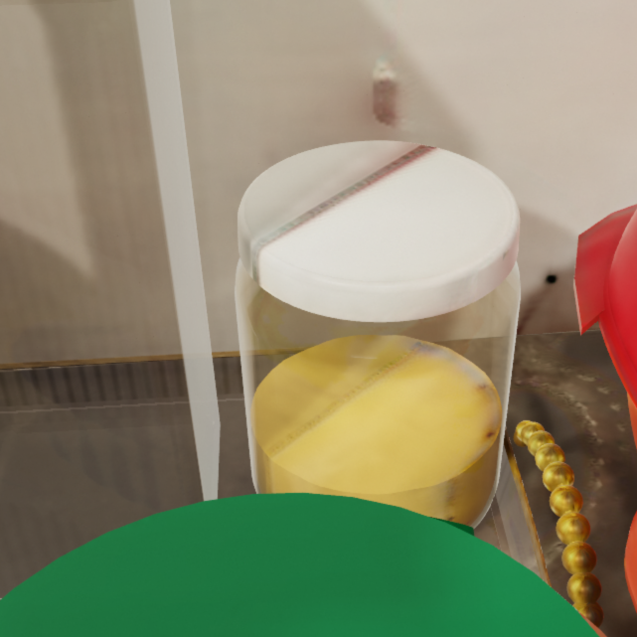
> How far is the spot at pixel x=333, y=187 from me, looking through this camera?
14.6 in.
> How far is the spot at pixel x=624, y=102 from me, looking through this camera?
18.2 in.
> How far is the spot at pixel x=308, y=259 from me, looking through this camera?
13.1 in.
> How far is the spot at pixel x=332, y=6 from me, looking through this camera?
16.8 in.
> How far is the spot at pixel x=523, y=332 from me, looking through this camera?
21.1 in.
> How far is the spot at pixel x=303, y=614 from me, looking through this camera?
3.0 in.
